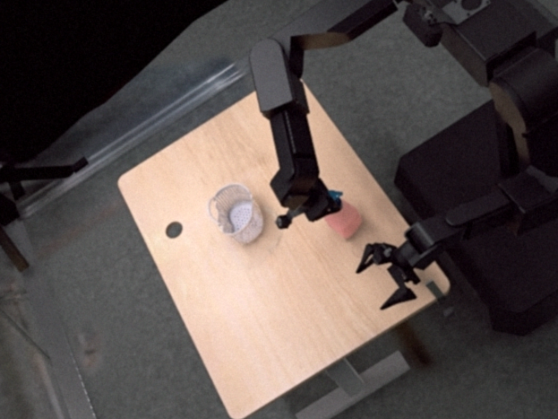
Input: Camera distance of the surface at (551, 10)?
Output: 2.8 metres
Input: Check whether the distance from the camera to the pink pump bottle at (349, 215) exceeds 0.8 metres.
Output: yes
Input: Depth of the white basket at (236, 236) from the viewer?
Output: 2.0 metres
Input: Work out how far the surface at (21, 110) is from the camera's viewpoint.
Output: 3.0 metres
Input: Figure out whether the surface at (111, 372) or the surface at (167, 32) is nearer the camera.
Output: the surface at (111, 372)
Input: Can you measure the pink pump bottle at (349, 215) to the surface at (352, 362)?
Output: 0.7 metres
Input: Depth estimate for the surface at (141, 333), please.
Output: 2.7 metres
